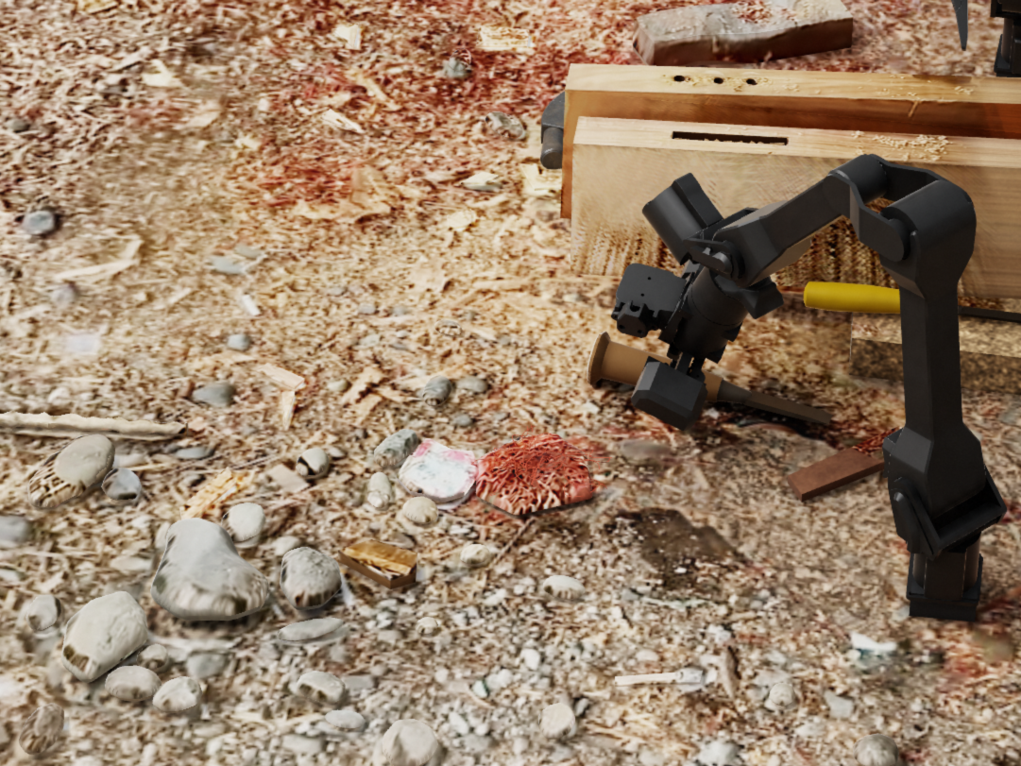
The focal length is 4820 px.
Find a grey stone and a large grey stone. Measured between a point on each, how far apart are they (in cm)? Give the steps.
Grey stone: pixel (93, 655), depth ≈ 419.1 cm
Large grey stone: pixel (195, 565), depth ≈ 425.8 cm
Offset in the image plane ≈ 11.4 cm
Depth offset = 425.8 - 419.1 = 6.7 cm
Straight-line distance = √(offset in the image plane² + depth offset²) = √(11.4² + 6.7²) = 13.2 cm
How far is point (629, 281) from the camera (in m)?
4.40
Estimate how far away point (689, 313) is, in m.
4.37
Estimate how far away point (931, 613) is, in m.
4.27
